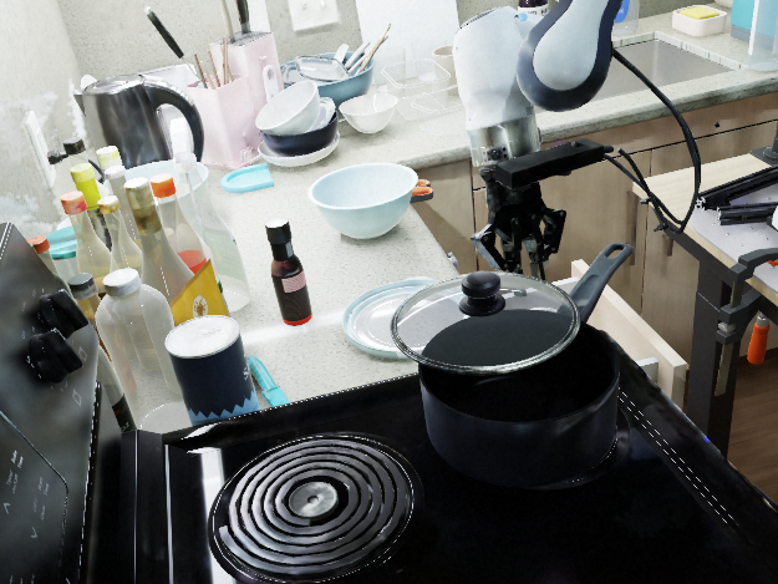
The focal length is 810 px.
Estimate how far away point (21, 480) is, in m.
0.559
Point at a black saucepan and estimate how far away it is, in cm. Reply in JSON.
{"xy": [569, 415], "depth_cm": 71.3}
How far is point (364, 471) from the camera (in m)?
0.823
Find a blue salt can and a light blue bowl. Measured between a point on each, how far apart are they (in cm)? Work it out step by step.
Blue salt can: pixel (215, 343), depth ≈ 91.6 cm
Light blue bowl: pixel (359, 208), depth ≈ 129.3 cm
Gap in the image plane ≈ 27.8 cm
Depth gap = 129.3 − 91.6 = 37.7 cm
Total distance = √(gap in the image plane² + depth gap²) = √(27.8² + 37.7²) = 46.8 cm
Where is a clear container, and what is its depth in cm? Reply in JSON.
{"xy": [416, 85], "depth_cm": 177.9}
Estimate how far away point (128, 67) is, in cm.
203.2
